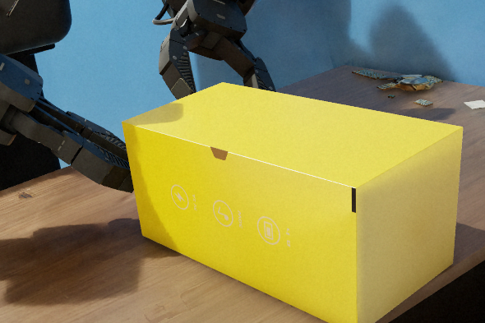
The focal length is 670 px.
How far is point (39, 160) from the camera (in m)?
1.299
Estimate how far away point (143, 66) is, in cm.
172.2
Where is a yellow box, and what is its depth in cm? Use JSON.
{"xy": [242, 172], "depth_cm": 53.1}
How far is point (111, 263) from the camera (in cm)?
65.7
